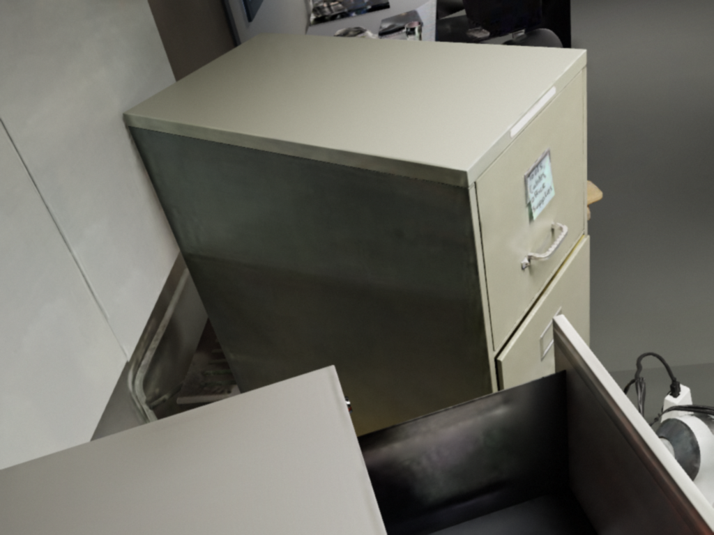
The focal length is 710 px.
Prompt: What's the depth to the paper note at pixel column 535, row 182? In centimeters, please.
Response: 105.3 centimeters

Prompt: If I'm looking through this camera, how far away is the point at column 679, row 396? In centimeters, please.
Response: 106.8 centimeters

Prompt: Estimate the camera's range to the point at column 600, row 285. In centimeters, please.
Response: 313.2 centimeters

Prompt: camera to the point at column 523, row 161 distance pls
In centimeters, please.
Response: 100.8 centimeters

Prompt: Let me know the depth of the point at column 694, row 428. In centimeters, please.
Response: 94.3 centimeters

